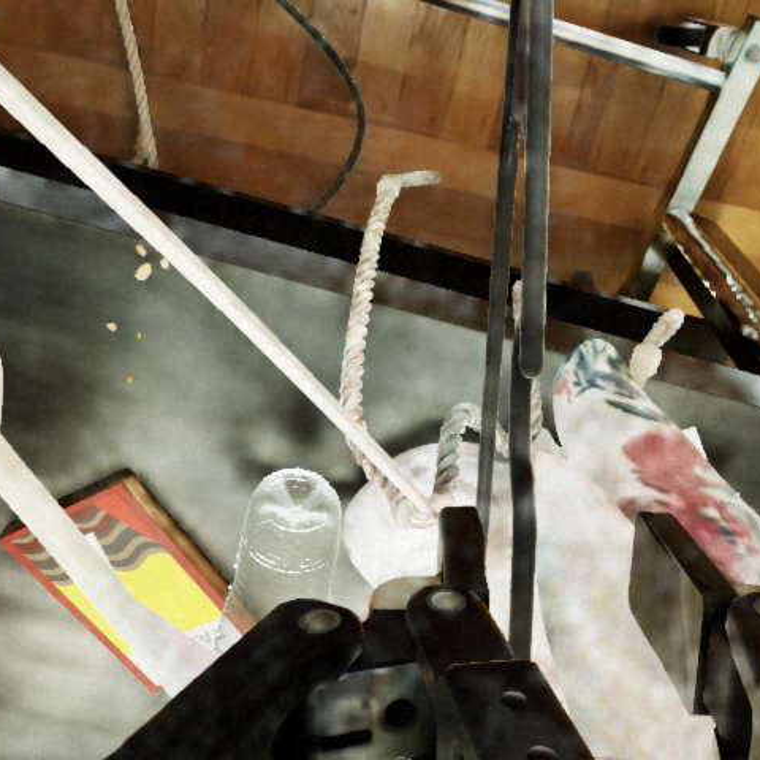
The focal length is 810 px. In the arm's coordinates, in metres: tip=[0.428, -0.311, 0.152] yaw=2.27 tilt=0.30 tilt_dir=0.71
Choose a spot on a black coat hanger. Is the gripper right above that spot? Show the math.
Black coat hanger: at (524, 37)
Spot straight below the gripper: (519, 410)
Error right in the picture ≈ 0.001 m
Error up in the picture ≈ 0.083 m
Picture right, in the arm's axes = (cos(yaw), sin(yaw)) = (cos(2.27), sin(2.27)) = (-0.644, 0.765)
Picture up, in the arm's axes = (-sin(yaw), cos(yaw)) = (-0.765, -0.644)
Move = error right × picture right + error up × picture up = 0.001 × (-0.644, 0.765) + 0.083 × (-0.765, -0.644) = (-0.064, -0.053) m
Target = tip + move = (0.428, -0.311) + (-0.064, -0.053) = (0.364, -0.364) m
Distance to move = √((-0.064)² + (-0.053)²) = 0.083 m
Lined up (within 0.02 m)? 0.083 ≥ 0.02, so no
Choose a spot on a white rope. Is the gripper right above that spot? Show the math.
White rope: at (368, 258)
Spot straight below the gripper: (519, 410)
Error right in the picture ≈ -0.052 m
Error up in the picture ≈ -0.073 m (as if seen from straight overhead; perspective puts the point's pixel above the landing spot)
Picture right, in the arm's axes = (cos(yaw), sin(yaw)) = (cos(2.27), sin(2.27)) = (-0.644, 0.765)
Picture up, in the arm's axes = (-sin(yaw), cos(yaw)) = (-0.765, -0.644)
Move = error right × picture right + error up × picture up = -0.052 × (-0.644, 0.765) + (-0.073) × (-0.765, -0.644) = (0.089, 0.007) m
Target = tip + move = (0.428, -0.311) + (0.089, 0.007) = (0.517, -0.304) m
Distance to move = √(0.089² + 0.007²) = 0.089 m
Lined up (within 0.02 m)? 0.089 ≥ 0.02, so no
